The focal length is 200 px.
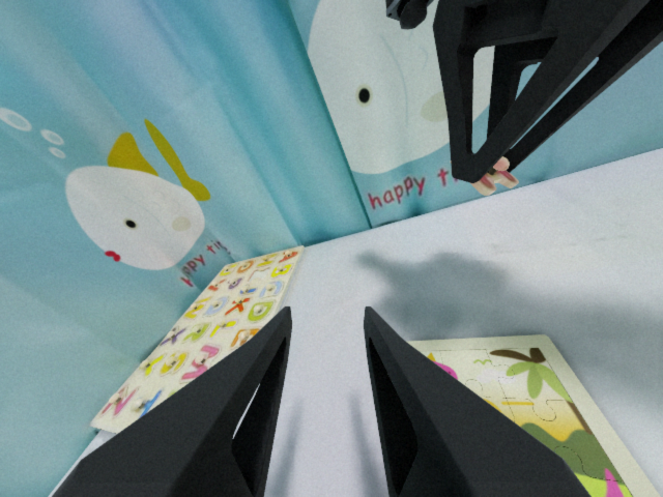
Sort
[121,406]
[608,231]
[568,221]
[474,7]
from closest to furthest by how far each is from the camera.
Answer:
[474,7]
[608,231]
[568,221]
[121,406]

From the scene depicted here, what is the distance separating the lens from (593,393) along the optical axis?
0.11 meters

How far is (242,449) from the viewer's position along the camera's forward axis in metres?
0.07

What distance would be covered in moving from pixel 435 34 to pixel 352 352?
22.0 cm

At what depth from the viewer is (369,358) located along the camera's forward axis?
0.10 metres

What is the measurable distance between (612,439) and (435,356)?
0.08m

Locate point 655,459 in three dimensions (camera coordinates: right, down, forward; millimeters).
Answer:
(146, 95, 91)

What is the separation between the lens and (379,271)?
0.843 ft

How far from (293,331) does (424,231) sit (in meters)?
0.22

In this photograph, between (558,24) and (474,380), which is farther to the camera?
(474,380)

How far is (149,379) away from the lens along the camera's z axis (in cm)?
26.4

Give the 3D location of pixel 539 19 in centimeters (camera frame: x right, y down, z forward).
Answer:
(7.6, -8.4, 7.4)

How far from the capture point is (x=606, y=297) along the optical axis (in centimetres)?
14.4

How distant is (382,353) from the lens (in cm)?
7.4

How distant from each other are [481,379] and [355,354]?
0.304 ft

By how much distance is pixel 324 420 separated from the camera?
0.15 metres

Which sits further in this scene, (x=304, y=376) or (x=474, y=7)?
(x=304, y=376)
